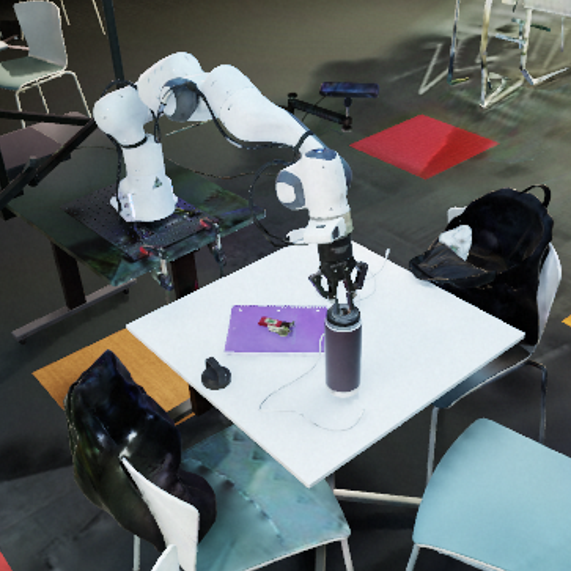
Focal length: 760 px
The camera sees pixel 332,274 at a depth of 5.4ft.
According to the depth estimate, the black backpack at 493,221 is 7.8ft from the camera.
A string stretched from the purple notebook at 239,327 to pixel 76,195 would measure 2.8ft.
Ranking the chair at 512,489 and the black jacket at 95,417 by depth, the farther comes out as the chair.
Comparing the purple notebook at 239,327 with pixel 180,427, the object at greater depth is pixel 180,427.
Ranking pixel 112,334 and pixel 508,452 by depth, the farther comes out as pixel 112,334.
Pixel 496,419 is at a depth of 9.1ft.
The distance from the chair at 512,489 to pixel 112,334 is 6.2ft.
